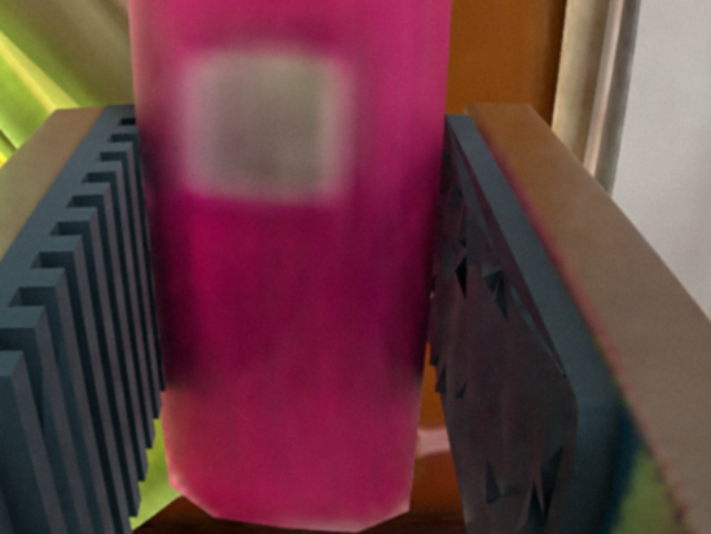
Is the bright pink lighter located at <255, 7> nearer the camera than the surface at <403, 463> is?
Yep.
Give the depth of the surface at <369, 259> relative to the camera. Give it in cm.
Roughly 6.5 centimetres.
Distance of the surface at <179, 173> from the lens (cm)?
Roughly 6.3 centimetres.
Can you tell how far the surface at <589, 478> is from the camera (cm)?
Roughly 3.5 centimetres.
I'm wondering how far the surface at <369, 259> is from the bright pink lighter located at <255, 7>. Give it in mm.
Roughly 21 millimetres.
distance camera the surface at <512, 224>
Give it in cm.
Roughly 5.1 centimetres.
